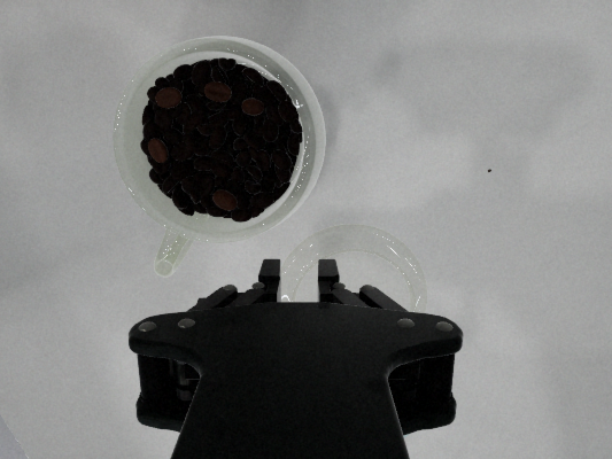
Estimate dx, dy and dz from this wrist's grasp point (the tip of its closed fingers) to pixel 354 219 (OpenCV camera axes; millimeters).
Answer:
(31, -26, 87)

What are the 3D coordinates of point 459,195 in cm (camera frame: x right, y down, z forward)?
(9.0, -2.0, 28.4)

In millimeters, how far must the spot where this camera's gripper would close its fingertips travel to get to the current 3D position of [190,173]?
71

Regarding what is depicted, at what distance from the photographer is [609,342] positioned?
30.7 centimetres

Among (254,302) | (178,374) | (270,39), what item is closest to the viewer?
(178,374)

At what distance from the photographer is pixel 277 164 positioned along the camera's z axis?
0.22 metres

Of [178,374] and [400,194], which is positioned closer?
[178,374]

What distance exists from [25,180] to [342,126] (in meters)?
0.18

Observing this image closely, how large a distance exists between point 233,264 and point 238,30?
13.3 cm

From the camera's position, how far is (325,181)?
0.28 meters

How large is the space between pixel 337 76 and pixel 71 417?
272 mm

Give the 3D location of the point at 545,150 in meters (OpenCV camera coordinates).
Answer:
(0.138, -0.045, 0.279)

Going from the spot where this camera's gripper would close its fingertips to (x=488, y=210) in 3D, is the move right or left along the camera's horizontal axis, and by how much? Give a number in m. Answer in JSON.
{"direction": "right", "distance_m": 0.111}

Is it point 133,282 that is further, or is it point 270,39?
point 133,282

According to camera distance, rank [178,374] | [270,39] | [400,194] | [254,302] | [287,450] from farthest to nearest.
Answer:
[400,194]
[270,39]
[254,302]
[178,374]
[287,450]

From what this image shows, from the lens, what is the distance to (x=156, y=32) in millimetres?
262

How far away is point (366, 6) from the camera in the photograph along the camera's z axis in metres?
0.26

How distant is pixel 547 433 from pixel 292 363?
0.28 meters

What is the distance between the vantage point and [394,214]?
28.7cm

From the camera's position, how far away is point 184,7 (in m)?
0.26

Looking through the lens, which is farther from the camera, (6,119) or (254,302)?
(6,119)

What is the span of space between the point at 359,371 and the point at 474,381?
0.768 feet

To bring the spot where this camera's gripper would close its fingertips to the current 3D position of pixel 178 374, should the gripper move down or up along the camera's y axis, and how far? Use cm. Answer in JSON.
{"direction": "down", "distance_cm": 1.9}

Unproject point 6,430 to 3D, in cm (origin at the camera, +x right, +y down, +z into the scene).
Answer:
(-71.4, 48.0, 115.5)

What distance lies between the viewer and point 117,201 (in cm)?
28.3

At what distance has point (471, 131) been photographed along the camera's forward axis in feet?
0.91

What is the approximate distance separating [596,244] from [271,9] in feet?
0.77
